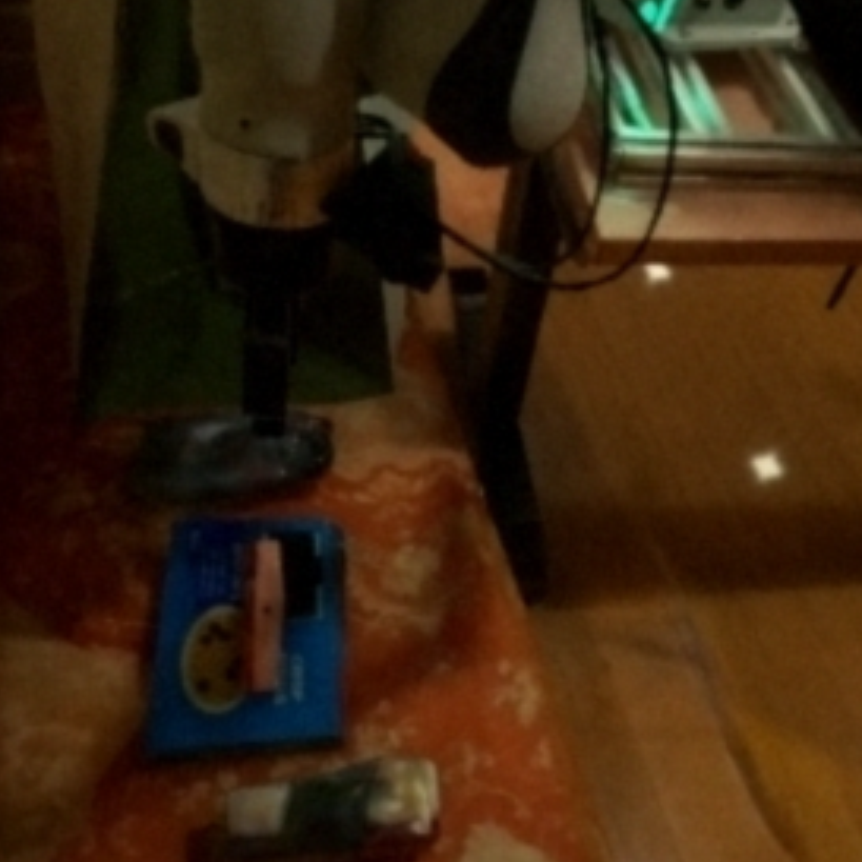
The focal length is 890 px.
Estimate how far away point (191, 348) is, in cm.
86.2
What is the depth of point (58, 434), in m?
0.828
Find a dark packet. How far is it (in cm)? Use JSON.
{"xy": [244, 468], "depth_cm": 79.2}
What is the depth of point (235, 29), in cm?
44.4
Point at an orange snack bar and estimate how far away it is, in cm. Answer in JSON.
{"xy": [260, 563], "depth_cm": 74.2}
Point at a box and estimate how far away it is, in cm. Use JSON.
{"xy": [194, 686], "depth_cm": 67.6}
